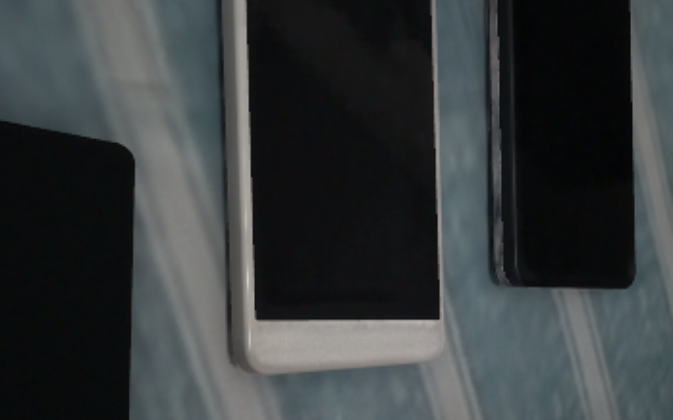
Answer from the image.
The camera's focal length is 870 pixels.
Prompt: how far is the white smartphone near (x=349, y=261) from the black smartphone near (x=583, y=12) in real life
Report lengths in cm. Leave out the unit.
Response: 15.0

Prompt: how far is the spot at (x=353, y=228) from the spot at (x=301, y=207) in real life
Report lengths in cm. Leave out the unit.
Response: 1.9

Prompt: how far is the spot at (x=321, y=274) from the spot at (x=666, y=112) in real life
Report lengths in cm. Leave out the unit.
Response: 21.7

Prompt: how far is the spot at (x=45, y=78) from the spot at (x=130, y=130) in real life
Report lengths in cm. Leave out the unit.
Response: 2.3

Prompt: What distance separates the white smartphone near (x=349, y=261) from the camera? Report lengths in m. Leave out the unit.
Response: 0.253

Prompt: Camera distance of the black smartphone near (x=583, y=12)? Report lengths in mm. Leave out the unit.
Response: 333

